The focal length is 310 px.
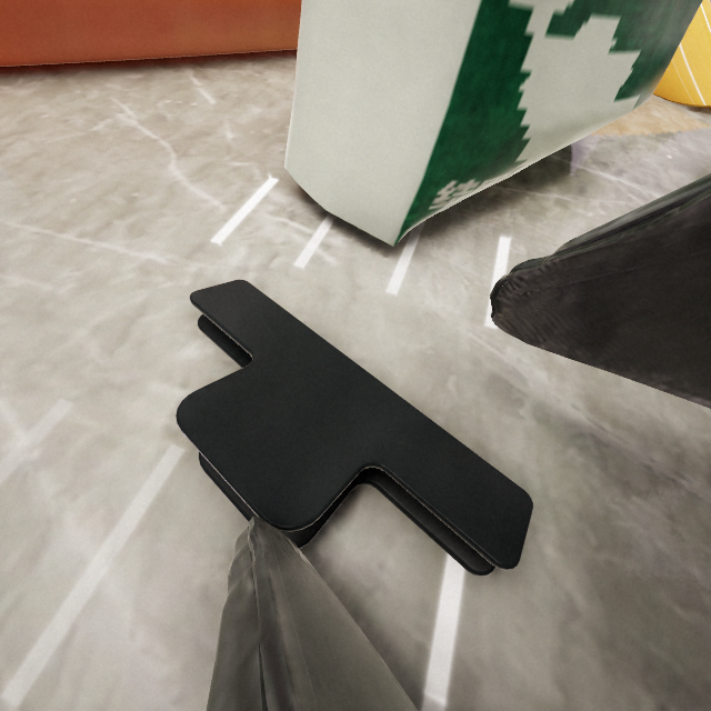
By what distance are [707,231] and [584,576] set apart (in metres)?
0.069

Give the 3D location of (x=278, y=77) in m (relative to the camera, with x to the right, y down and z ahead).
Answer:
(-0.051, -0.183, 0.205)

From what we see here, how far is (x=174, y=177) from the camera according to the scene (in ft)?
0.460

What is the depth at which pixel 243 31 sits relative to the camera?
205mm

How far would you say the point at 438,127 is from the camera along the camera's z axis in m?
0.081

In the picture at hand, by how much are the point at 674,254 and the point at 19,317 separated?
15.6 cm

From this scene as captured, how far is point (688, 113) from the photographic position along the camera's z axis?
0.196m

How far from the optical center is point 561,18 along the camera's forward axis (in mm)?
73

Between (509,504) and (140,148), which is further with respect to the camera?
(140,148)

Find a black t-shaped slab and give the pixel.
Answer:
[274,430]

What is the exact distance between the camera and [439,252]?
119 millimetres

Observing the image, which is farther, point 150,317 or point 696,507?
point 150,317

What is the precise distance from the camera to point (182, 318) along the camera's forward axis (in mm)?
99

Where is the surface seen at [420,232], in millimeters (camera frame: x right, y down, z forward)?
(26, -49, 125)

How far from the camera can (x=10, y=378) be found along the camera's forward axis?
86 millimetres

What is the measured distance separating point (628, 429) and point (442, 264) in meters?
0.074

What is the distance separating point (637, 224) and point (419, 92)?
0.220ft

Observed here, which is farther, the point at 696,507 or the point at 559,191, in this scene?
the point at 559,191
